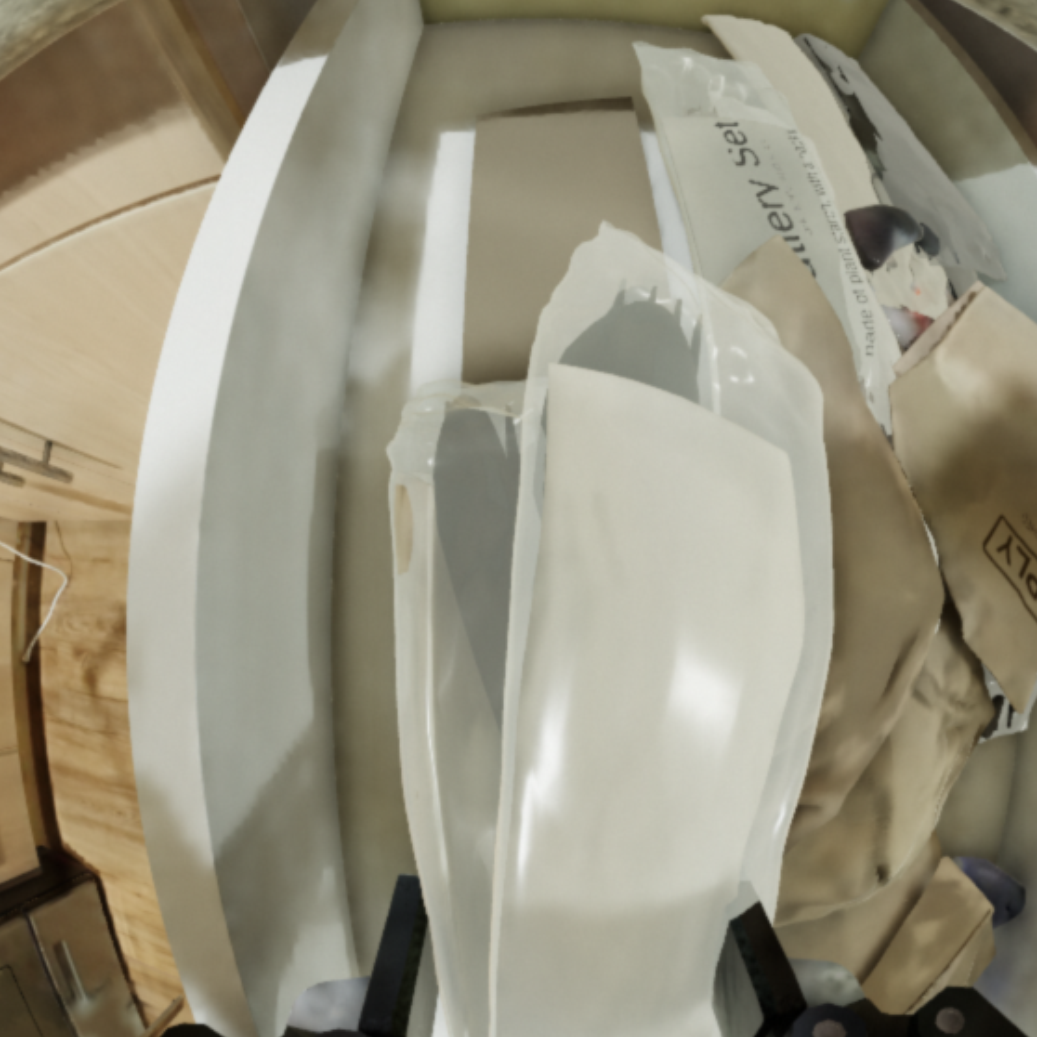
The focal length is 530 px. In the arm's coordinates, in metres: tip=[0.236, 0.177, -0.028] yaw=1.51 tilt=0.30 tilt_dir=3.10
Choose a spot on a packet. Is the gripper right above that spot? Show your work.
Packet: at (883, 151)
Going straight down, the gripper lands at: (568, 865)
Offset right in the picture ~ 0.116 m
Offset up in the picture ~ 0.211 m
Picture right, in the arm's axes = (cos(yaw), sin(yaw)) = (cos(1.51), sin(1.51)) = (0.061, 0.998)
Picture up, in the arm's axes = (-sin(yaw), cos(yaw)) = (-0.998, 0.061)
Move = offset right * picture right + offset up * picture up = 0.116 * (0.061, 0.998) + 0.211 * (-0.998, 0.061) = (-0.204, 0.129) m
Target = tip + move = (0.236, 0.177) + (-0.204, 0.129) = (0.032, 0.306) m
Length of the move = sqrt((-0.204)**2 + 0.129**2) = 0.241 m
Lined up (within 0.02 m)? 0.241 >= 0.02, so no
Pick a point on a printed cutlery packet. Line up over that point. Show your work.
Printed cutlery packet: at (725, 119)
Going straight down, the gripper lands at: (568, 865)
Offset right in the picture ~ 0.046 m
Offset up in the picture ~ 0.192 m
Picture right, in the arm's axes = (cos(yaw), sin(yaw)) = (cos(1.51), sin(1.51)) = (0.061, 0.998)
Picture up, in the arm's axes = (-sin(yaw), cos(yaw)) = (-0.998, 0.061)
Move = offset right * picture right + offset up * picture up = 0.046 * (0.061, 0.998) + 0.192 * (-0.998, 0.061) = (-0.189, 0.058) m
Target = tip + move = (0.236, 0.177) + (-0.189, 0.058) = (0.047, 0.235) m
Length of the move = sqrt((-0.189)**2 + 0.058**2) = 0.198 m
Lined up before the move (within 0.02 m)? 0.198 >= 0.02, so no
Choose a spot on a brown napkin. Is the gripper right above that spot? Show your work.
Brown napkin: at (1002, 450)
Going straight down, the gripper lands at: (568, 865)
Offset right in the picture ~ 0.117 m
Offset up in the picture ~ 0.096 m
Picture right, in the arm's axes = (cos(yaw), sin(yaw)) = (cos(1.51), sin(1.51)) = (0.061, 0.998)
Picture up, in the arm's axes = (-sin(yaw), cos(yaw)) = (-0.998, 0.061)
Move = offset right * picture right + offset up * picture up = 0.117 * (0.061, 0.998) + 0.096 * (-0.998, 0.061) = (-0.089, 0.123) m
Target = tip + move = (0.236, 0.177) + (-0.089, 0.123) = (0.147, 0.300) m
Length of the move = sqrt((-0.089)**2 + 0.123**2) = 0.152 m
Lined up (within 0.02 m)? 0.152 >= 0.02, so no
